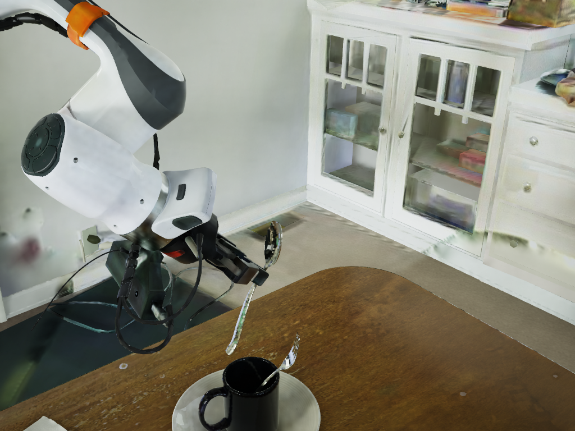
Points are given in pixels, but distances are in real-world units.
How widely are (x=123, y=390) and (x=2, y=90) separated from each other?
1.563m

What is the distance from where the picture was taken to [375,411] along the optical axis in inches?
39.12

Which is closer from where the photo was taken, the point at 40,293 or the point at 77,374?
the point at 77,374

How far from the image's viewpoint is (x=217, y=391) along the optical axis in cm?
89.3

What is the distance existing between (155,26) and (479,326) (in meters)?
1.880

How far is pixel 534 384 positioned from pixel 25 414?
82.1 centimetres

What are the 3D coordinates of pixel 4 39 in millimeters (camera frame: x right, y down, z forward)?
(-966, -600, 2156)

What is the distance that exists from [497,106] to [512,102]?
0.073 metres

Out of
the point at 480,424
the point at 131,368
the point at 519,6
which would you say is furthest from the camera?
the point at 519,6

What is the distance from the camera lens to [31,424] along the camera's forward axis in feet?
3.155

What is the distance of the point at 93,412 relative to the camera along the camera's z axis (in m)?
0.985

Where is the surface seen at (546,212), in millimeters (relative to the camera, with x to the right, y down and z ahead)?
(1008, -10, 2459)

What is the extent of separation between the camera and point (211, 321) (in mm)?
1197

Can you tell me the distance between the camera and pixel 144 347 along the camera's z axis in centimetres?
236.1

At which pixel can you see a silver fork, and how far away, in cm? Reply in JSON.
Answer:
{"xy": [289, 358], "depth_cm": 91.3}

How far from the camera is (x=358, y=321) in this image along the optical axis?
1.204 meters

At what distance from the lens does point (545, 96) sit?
230.6 centimetres

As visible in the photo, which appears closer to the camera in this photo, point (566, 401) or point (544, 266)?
point (566, 401)

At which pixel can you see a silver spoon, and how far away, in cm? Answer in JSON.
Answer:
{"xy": [273, 241], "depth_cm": 87.7}
